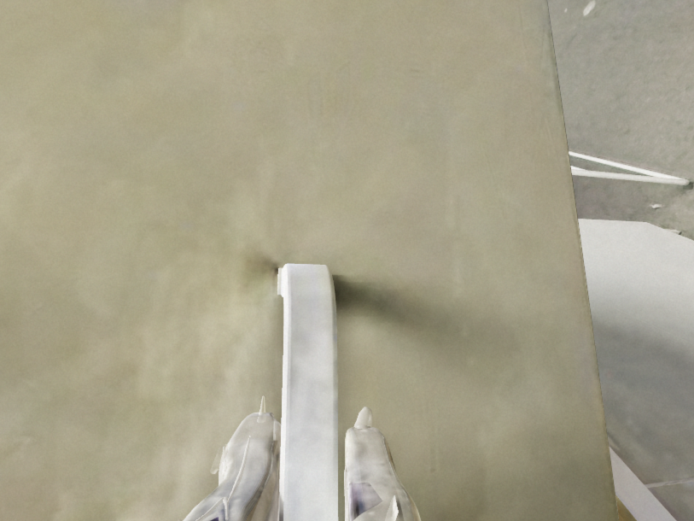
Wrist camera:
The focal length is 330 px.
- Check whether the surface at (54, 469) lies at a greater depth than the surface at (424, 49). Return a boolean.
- false
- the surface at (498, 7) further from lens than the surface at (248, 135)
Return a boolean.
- true
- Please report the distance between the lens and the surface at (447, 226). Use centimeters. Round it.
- 10 centimeters
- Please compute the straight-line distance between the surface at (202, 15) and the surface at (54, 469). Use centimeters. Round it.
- 12 centimeters
